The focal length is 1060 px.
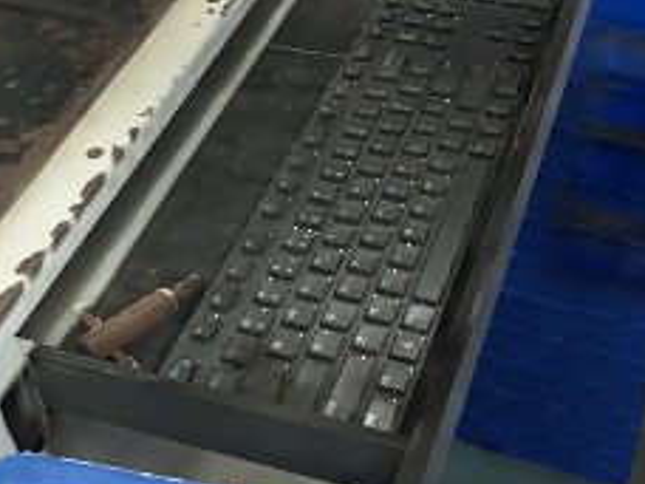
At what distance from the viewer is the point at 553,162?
0.999 meters

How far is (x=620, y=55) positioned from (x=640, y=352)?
0.384 meters

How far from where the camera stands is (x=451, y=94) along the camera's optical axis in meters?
0.673

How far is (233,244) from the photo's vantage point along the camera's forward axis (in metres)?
0.622

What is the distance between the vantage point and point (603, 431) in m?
1.254

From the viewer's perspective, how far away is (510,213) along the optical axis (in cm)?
56.9

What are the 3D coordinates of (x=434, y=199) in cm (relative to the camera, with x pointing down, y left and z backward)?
(-2.4, -6.4, -60.5)

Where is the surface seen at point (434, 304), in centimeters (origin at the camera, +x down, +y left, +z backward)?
(3.2, -5.9, -55.4)

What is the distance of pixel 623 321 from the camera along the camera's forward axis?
110.2 centimetres

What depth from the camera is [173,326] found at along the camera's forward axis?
1.911 ft

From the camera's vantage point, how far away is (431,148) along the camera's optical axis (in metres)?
0.640

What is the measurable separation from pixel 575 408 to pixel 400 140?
2.289ft

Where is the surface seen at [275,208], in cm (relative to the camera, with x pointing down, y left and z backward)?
(-2.0, 2.6, -60.9)

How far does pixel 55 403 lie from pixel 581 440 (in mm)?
873

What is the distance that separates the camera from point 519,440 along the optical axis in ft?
4.378
